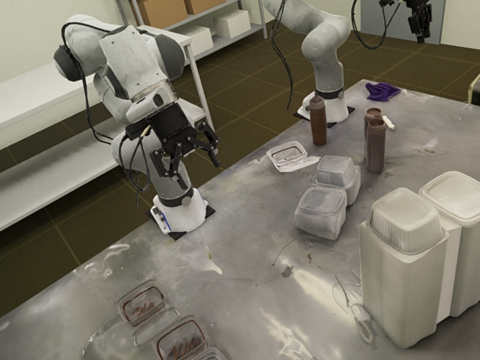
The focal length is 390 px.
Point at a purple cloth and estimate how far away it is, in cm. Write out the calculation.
Pixel: (387, 92)
Edge pixels: (369, 92), (399, 92)
Apparent size = 399 - 369 = 30 px
Physical size ≈ 12.6 cm
Distance from the camera = focal length * physical size / apparent size = 390 * 12.6 / 30 = 163.8 cm
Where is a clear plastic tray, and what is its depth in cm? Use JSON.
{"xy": [280, 154], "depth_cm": 147.5}
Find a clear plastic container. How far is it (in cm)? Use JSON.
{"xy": [321, 204], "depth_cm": 113.4}
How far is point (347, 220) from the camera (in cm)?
118.0
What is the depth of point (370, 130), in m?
1.23
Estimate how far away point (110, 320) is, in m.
1.07
